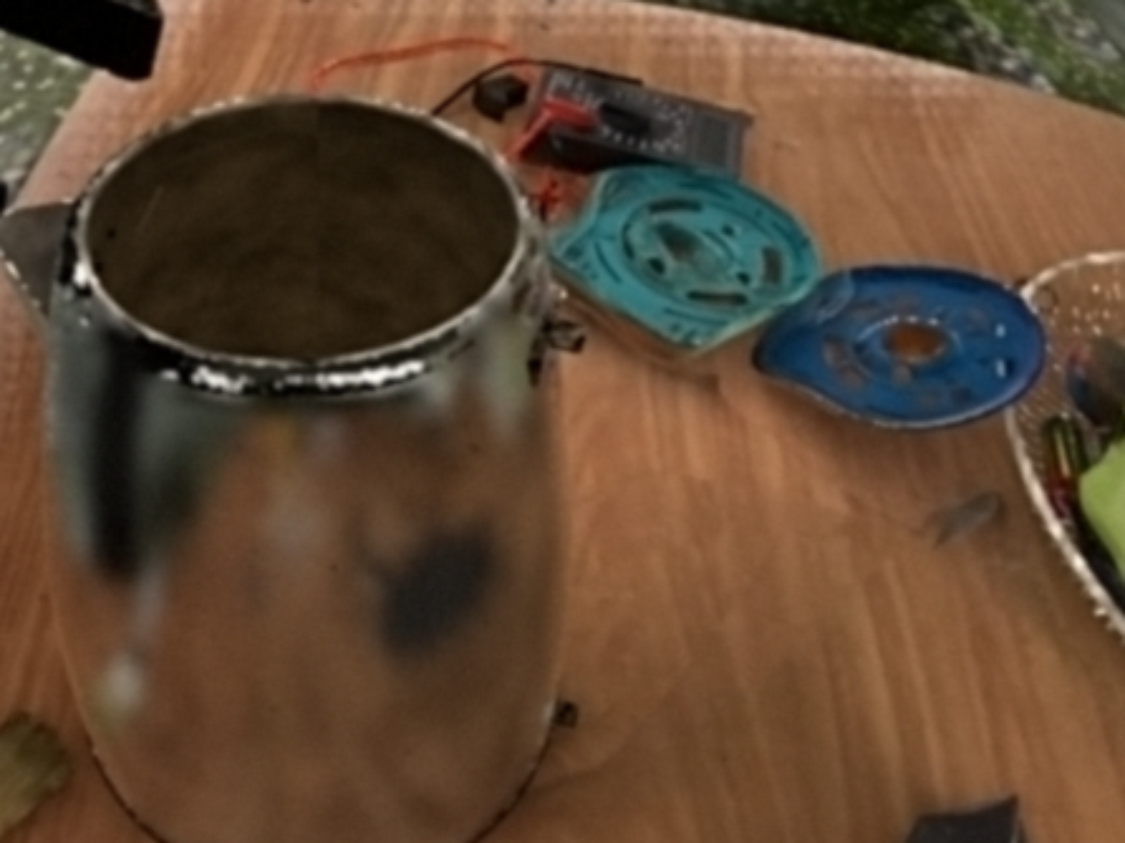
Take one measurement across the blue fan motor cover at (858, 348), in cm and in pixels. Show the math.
Real size ≈ 13.3 cm
Edges: (754, 348), (1046, 348)
Apparent size = 1046 - 754 = 292 px
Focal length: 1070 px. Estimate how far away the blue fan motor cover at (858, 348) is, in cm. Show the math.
Depth = focal length × real size / apparent size = 1070 × 13.3 / 292 = 48.7 cm
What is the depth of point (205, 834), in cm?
26.0
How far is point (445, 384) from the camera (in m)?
0.187
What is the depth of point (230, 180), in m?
0.243
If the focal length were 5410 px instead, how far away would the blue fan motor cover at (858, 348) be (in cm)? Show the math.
Depth = focal length × real size / apparent size = 5410 × 13.3 / 292 = 246.4 cm
